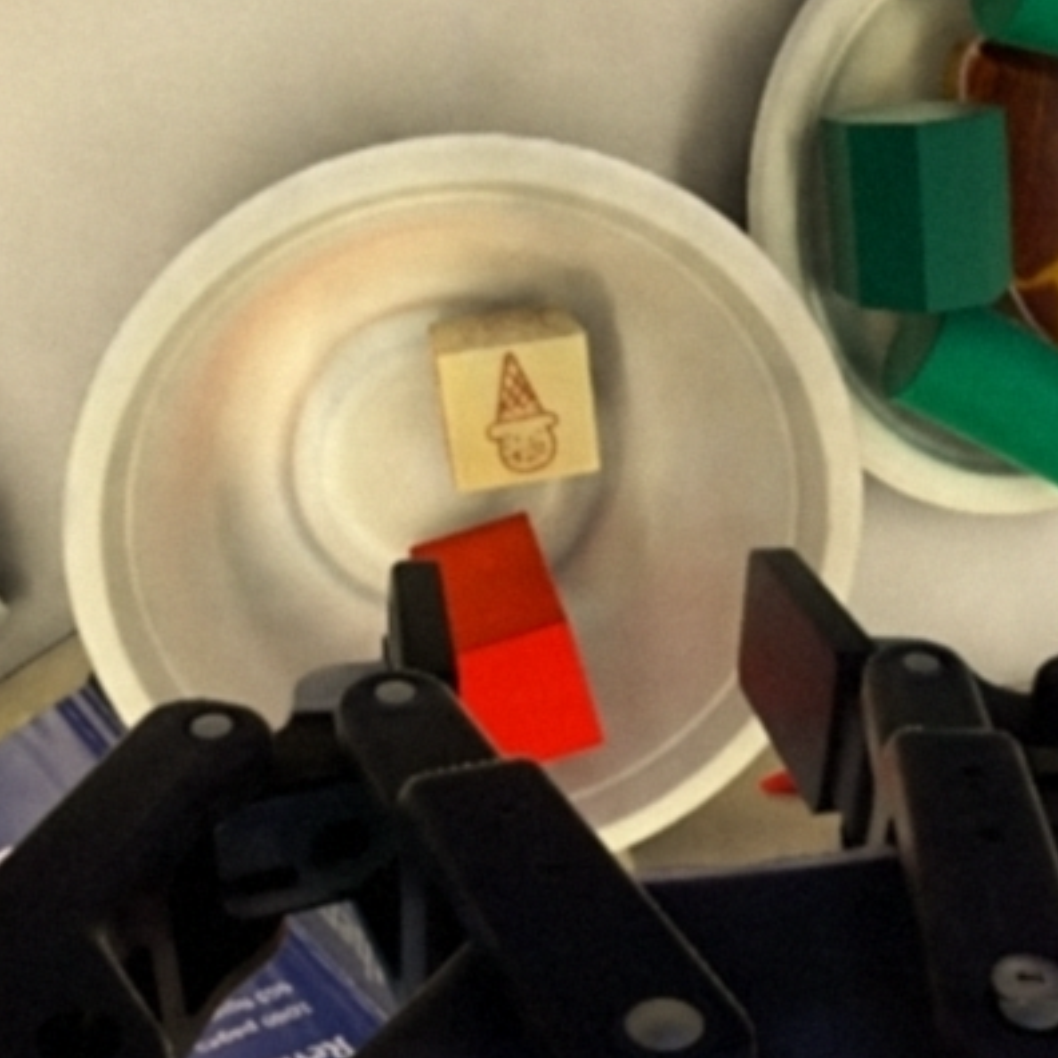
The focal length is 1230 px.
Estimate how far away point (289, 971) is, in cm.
27.3
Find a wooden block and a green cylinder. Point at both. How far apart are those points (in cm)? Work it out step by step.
Wooden block: pixel (538, 372), depth ≈ 24.2 cm
Green cylinder: pixel (933, 356), depth ≈ 25.0 cm
Offset across the image ≈ 8.8 cm
Depth offset = 25.0 - 24.2 = 0.8 cm
Straight-line distance = √(offset across the image² + depth offset²) = √(8.8² + 0.8²) = 8.8 cm
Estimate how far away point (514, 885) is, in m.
0.08
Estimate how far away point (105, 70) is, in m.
0.26
